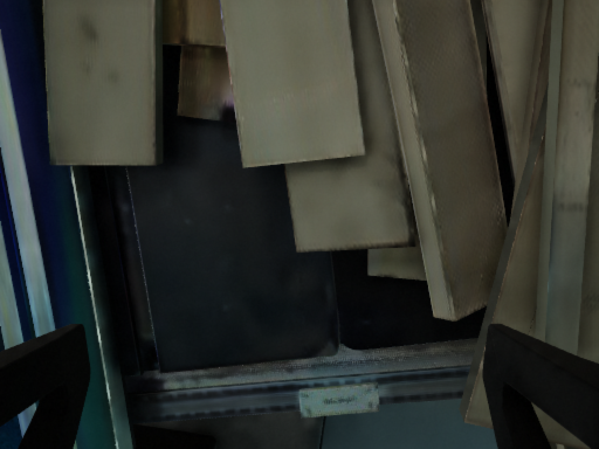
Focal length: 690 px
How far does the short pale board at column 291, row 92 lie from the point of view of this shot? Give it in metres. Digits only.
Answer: 0.35
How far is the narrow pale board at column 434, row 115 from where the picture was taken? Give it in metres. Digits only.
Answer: 0.35
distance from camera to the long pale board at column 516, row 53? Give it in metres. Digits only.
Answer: 0.34
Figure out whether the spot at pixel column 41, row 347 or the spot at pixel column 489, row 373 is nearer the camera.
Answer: spot at pixel column 41, row 347
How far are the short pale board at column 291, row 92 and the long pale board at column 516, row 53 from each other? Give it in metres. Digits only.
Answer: 0.11
